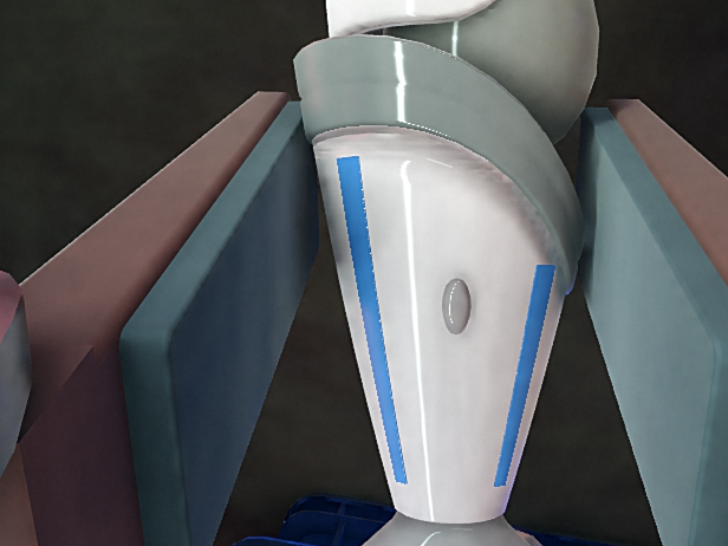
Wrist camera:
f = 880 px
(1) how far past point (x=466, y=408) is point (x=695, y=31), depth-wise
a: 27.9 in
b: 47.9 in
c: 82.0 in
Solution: a: 27.9 in
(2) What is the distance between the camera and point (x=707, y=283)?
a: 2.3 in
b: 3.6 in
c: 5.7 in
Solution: a: 2.3 in
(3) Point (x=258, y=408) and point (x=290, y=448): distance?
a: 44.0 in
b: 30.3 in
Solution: b: 30.3 in
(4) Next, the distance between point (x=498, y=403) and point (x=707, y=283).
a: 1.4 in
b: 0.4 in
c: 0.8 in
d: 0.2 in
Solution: a: 1.4 in
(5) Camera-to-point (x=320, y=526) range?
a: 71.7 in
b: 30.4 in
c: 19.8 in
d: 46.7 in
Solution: b: 30.4 in
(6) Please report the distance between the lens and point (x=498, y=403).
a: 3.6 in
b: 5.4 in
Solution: a: 3.6 in
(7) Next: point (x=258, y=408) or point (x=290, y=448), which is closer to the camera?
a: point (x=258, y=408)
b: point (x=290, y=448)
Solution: a: point (x=258, y=408)
